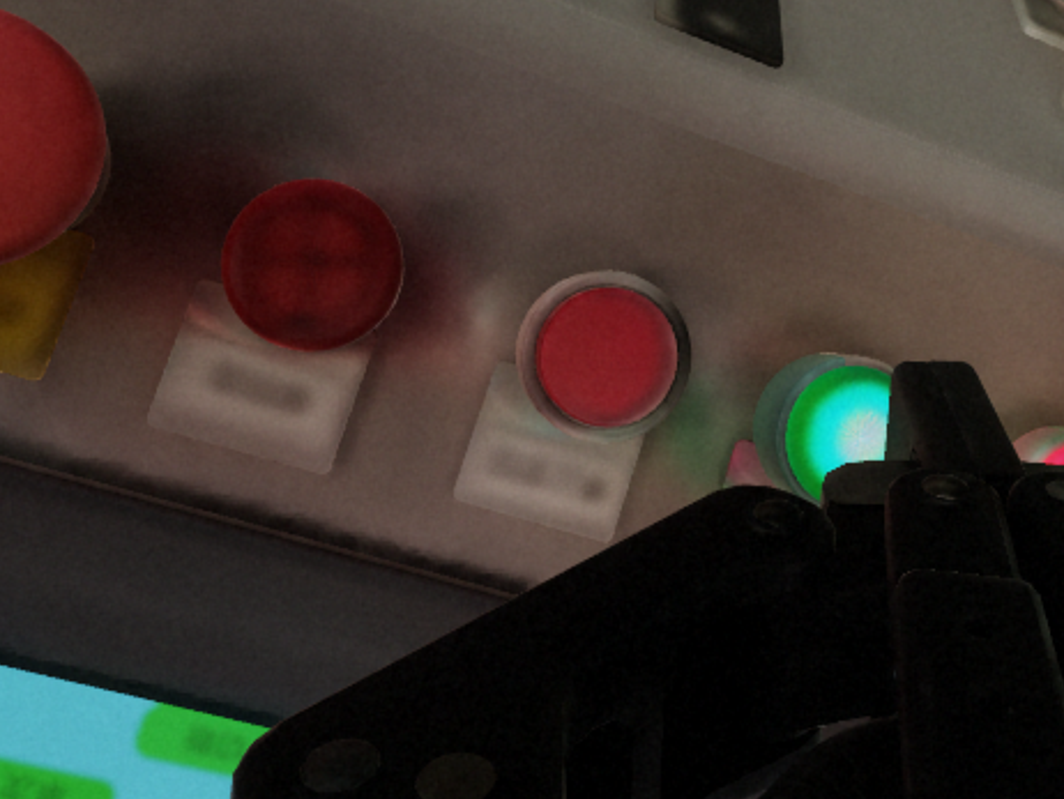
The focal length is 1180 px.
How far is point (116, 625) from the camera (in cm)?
19.2
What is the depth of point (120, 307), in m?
0.20
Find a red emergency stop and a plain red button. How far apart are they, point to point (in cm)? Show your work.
Red emergency stop: at (1, 150), depth ≈ 16.5 cm
Plain red button: at (602, 344), depth ≈ 20.6 cm
Gap across the image ≈ 8.5 cm
Depth gap = 20.6 - 16.5 = 4.1 cm
Straight-line distance = √(gap across the image² + depth gap²) = √(8.5² + 4.1²) = 9.4 cm
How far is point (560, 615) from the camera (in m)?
0.10
